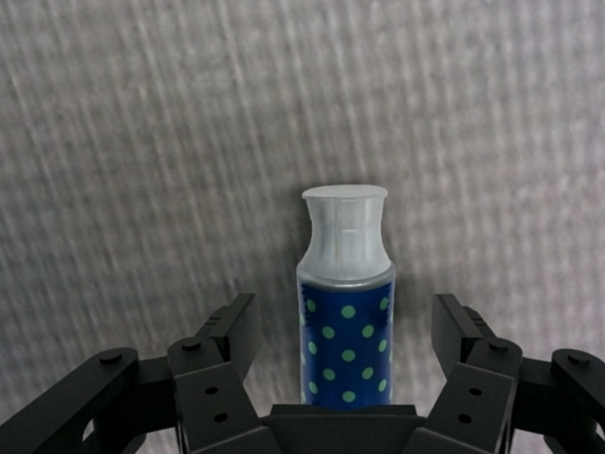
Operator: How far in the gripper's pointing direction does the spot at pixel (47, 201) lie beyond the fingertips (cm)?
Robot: Looks like 2.2 cm.
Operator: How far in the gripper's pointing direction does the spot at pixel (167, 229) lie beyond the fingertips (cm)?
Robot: Looks like 2.2 cm.
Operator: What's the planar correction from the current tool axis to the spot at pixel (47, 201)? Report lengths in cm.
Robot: The sideways and vertical offset from the gripper's axis to the spot at pixel (47, 201) is 12.7 cm left and 4.2 cm up.
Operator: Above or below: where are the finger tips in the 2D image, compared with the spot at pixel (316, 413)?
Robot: The finger tips appear above the spot at pixel (316, 413) in the 2D image.
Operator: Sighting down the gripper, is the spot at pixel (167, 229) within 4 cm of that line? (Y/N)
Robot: N
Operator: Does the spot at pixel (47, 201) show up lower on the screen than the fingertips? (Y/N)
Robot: N.
